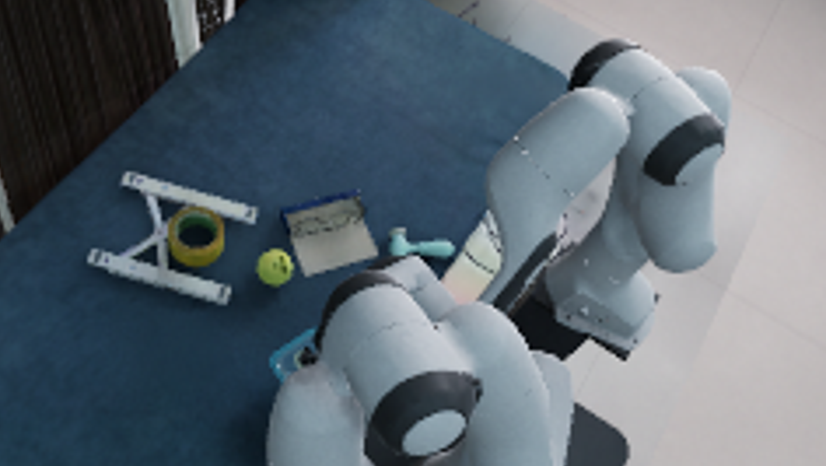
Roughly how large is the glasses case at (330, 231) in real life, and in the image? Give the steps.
True size ≈ 15.7 cm
Edges: (290, 243), (363, 222)
Size in the image = √((363 - 290)² + (243 - 222)²) = 76 px
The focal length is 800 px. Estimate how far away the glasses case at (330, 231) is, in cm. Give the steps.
Depth = focal length · true size / size in the image = 800 · 15.7 / 76 = 165.3 cm
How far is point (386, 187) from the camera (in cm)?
166.5
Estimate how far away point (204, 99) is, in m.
1.72
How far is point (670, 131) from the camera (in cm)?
95.9
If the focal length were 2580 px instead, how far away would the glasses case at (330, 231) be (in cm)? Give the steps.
Depth = focal length · true size / size in the image = 2580 · 15.7 / 76 = 533.0 cm
